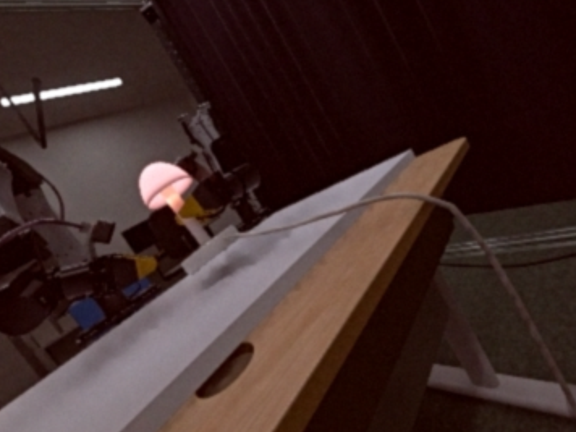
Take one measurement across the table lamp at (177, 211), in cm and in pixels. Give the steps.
Actual size ≈ 19.0 cm
Opposite edges: (142, 172), (216, 255)
Size in pixels = √((216 - 142)² + (255 - 172)²) = 111 px
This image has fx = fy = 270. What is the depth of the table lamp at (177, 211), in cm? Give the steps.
Depth = focal length · actual size / size in pixels = 270 · 19.0 / 111 = 46.2 cm
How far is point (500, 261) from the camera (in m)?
1.045
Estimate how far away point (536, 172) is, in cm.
117.9
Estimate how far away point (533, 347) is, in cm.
70.1
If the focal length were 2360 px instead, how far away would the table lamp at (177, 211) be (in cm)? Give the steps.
Depth = focal length · actual size / size in pixels = 2360 · 19.0 / 111 = 404.0 cm
